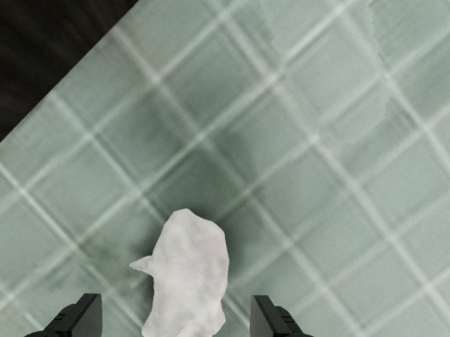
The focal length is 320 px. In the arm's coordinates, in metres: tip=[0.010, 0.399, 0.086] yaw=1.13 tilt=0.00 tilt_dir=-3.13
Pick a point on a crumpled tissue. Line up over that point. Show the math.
Crumpled tissue: pixel (181, 310)
Spot straight below the gripper: (176, 305)
Gap right in the picture ≈ 0.002 m
Gap up in the picture ≈ -0.002 m
Picture right, in the arm's axes = (cos(yaw), sin(yaw)) = (cos(1.13), sin(1.13)) = (0.427, 0.904)
Picture up, in the arm's axes = (-sin(yaw), cos(yaw)) = (-0.904, 0.427)
Move = gap right × picture right + gap up × picture up = 0.002 × (0.427, 0.904) + (-0.002) × (-0.904, 0.427) = (0.003, 0.001) m
New position = tip + move = (0.010, 0.399) + (0.003, 0.001) = (0.013, 0.400) m
Distance to move = √(0.003² + 0.001²) = 0.003 m
Already lined up (within 0.02 m)? 0.003 < 0.02, so yes
